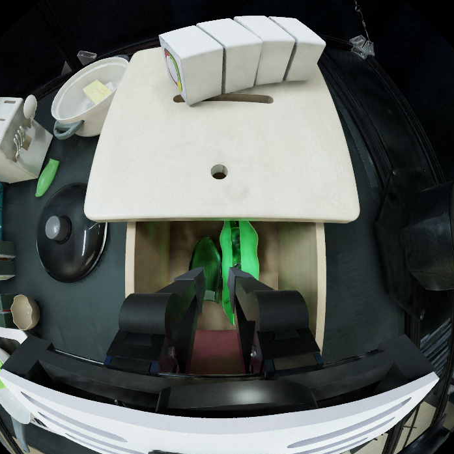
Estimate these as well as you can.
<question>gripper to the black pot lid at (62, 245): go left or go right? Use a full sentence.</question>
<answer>The black pot lid at (62, 245) lies to the gripper's left.</answer>
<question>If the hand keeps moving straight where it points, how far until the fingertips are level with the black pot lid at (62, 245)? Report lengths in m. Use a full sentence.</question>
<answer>In the pointing direction, the distance still to close between the jaws and the black pot lid at (62, 245) is 0.043m.</answer>
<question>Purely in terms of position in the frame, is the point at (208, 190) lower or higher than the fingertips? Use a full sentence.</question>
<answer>The point at (208, 190) is higher in the frame.</answer>
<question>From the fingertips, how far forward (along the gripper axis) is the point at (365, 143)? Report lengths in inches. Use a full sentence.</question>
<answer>Along where the gripper points, the separation between its tips and the point at (365, 143) is 4.7in.</answer>
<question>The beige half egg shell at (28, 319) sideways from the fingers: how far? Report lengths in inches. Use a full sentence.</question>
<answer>Taken left-right from the claw, the beige half egg shell at (28, 319) is located 10.0in left.</answer>
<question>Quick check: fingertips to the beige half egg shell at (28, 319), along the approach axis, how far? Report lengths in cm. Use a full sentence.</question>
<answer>Only counting the approach direction, the beige half egg shell at (28, 319) is forward of the fingertip plane by 0.6cm.</answer>
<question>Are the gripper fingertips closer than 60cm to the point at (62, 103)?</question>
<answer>Yes.</answer>
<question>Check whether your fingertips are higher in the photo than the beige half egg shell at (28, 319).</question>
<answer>Yes.</answer>
